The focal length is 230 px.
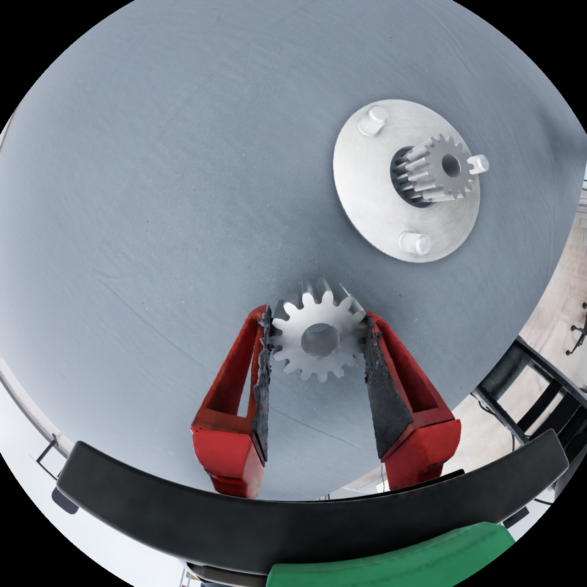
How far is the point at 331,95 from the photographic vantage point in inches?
5.19

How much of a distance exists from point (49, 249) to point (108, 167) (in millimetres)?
143

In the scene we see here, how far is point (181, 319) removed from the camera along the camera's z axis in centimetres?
18.7

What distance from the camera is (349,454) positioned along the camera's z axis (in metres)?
0.241

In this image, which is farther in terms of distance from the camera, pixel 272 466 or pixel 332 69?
pixel 272 466

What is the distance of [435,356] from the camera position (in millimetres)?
197

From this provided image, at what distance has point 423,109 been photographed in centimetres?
12.4

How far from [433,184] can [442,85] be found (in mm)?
144

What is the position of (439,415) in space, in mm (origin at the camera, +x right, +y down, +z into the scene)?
(38, 32, 46)

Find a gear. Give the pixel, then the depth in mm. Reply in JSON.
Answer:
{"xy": [304, 312], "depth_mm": 87}

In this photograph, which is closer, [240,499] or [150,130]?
[240,499]

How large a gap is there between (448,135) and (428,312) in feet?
0.526

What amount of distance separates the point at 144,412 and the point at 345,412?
0.250 m

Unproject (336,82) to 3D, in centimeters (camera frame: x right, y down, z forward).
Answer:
(3.5, -16.9, 12.8)

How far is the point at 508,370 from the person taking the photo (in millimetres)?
354

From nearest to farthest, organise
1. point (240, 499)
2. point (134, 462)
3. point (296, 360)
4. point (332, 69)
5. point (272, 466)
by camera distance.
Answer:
point (240, 499)
point (296, 360)
point (332, 69)
point (272, 466)
point (134, 462)

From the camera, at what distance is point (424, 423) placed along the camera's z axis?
44 millimetres

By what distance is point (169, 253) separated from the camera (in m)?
0.170
